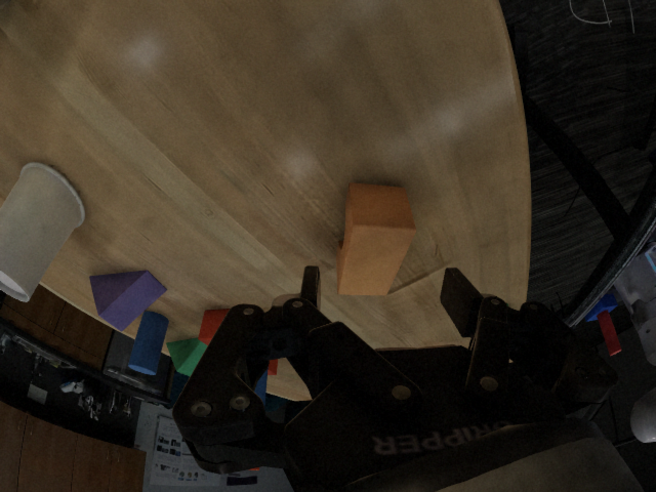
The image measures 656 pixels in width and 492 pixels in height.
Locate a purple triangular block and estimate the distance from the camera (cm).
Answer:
[113,302], 25.0 cm

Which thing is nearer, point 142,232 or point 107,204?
point 107,204

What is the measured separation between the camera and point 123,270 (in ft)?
0.889

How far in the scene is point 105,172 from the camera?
0.571 ft

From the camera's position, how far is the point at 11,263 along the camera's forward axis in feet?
0.410

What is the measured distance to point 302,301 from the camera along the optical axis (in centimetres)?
11.6

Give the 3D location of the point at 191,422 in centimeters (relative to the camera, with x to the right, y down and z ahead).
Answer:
(-3.3, 4.2, 5.9)

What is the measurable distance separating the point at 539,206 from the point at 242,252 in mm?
1814

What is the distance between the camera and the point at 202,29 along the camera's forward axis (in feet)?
0.363

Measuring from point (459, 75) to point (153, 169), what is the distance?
195 millimetres

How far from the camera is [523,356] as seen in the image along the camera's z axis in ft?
0.366

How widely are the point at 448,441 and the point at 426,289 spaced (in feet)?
0.803

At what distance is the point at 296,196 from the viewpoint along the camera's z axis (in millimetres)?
198

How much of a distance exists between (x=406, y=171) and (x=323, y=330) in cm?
12.6

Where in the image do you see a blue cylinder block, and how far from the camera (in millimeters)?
[145, 353], 308 millimeters

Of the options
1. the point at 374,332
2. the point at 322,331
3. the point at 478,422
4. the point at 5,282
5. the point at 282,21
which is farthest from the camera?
the point at 374,332

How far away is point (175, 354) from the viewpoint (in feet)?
1.332

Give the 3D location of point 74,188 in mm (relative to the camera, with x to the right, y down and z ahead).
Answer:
(-203, -46, 180)

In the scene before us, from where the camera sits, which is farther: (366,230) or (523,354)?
(366,230)
